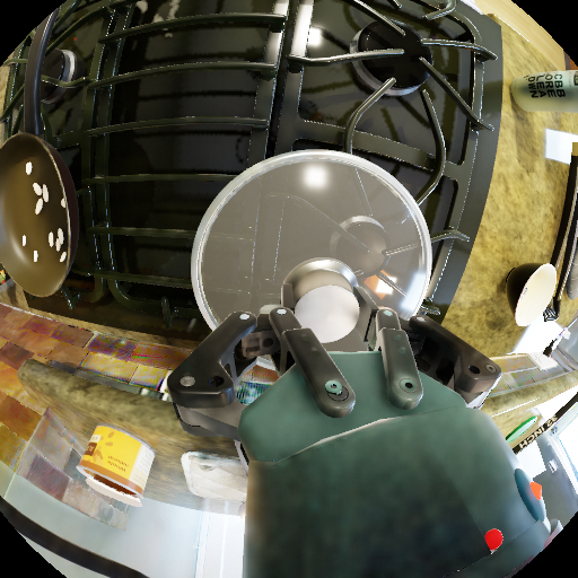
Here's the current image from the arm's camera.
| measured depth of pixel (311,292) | 5.6 in. |
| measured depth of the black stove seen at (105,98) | 6.5 in. |
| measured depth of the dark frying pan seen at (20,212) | 7.3 in. |
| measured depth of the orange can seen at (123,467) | 6.9 in. |
